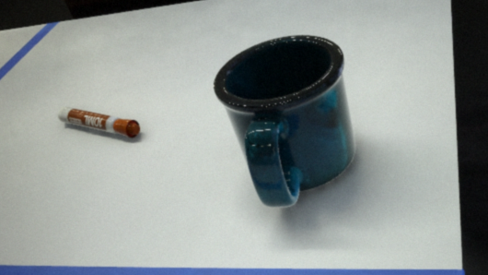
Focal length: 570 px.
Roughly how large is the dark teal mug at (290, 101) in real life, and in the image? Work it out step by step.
True size ≈ 12.9 cm
Edge pixels: (265, 41), (325, 183)
Apparent size = sqrt((325 - 265)^2 + (183 - 41)^2) = 154 px
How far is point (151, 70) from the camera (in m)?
0.71
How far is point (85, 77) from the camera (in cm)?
73.8
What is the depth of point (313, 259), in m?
0.41
